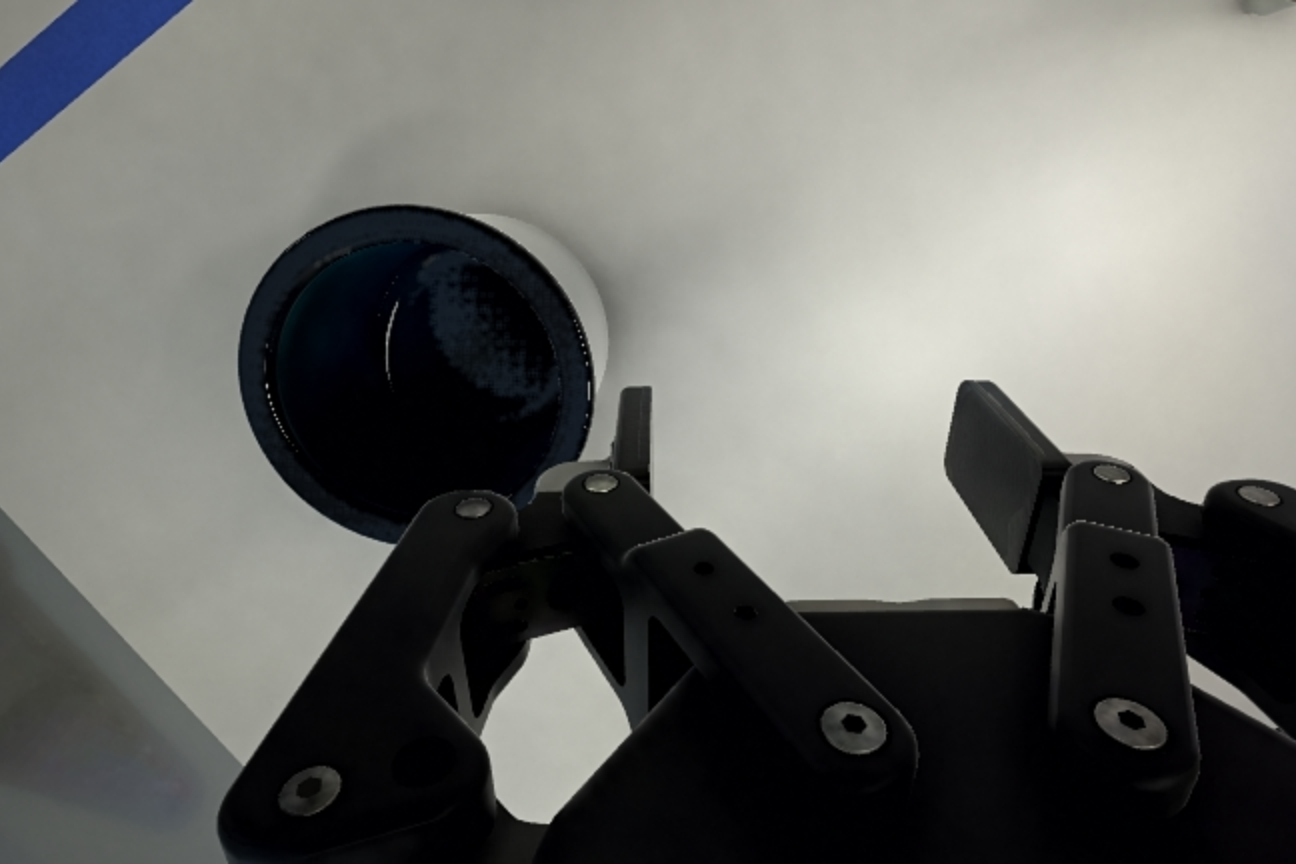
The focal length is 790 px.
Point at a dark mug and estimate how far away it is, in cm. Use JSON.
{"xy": [451, 313], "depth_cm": 30.3}
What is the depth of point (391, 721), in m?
0.079
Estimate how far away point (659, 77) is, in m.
0.291
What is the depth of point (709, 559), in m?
0.096
